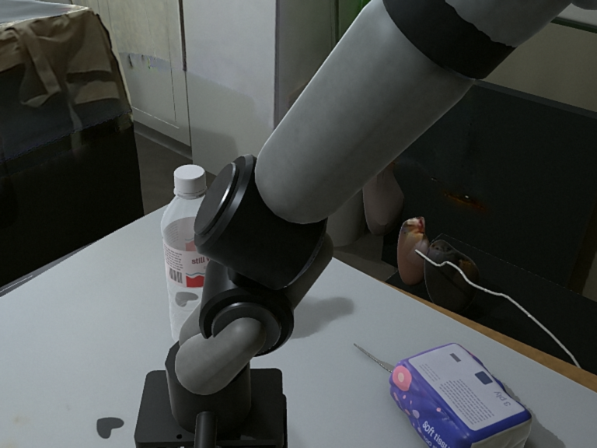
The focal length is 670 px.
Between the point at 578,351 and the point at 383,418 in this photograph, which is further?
the point at 578,351

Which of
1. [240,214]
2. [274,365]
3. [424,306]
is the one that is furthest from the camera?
[424,306]

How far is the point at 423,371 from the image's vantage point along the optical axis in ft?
2.202

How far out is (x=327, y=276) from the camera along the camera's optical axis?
88.1 centimetres

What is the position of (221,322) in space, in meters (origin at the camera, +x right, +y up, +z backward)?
(-0.045, -0.058, -0.398)

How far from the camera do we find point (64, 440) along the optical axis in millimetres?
654

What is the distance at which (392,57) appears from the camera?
0.940 ft

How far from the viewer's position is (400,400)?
67.7 cm

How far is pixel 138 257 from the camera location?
0.899 meters

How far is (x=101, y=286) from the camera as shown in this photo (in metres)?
0.847

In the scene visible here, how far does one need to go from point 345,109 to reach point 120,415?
492 mm

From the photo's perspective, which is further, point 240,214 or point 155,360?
point 155,360

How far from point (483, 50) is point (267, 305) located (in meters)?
0.194

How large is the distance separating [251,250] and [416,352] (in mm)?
456

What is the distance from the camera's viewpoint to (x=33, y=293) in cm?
83.0

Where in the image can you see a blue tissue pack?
[444, 408]

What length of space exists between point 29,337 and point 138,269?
0.538 feet

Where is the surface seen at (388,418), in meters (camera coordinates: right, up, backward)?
(0.093, -0.200, -0.691)
